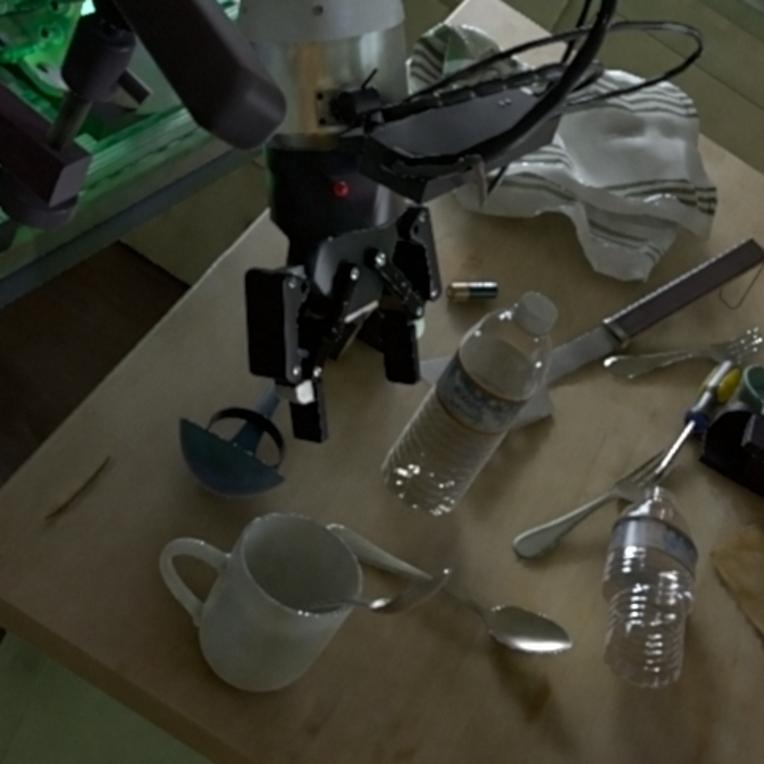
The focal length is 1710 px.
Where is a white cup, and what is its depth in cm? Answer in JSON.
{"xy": [238, 631], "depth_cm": 105.5}
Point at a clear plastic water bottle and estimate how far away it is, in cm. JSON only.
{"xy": [503, 387], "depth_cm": 118.2}
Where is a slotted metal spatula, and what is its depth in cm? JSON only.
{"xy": [706, 281], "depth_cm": 160.4}
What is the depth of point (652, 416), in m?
1.494
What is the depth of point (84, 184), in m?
1.425
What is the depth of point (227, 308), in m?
1.337
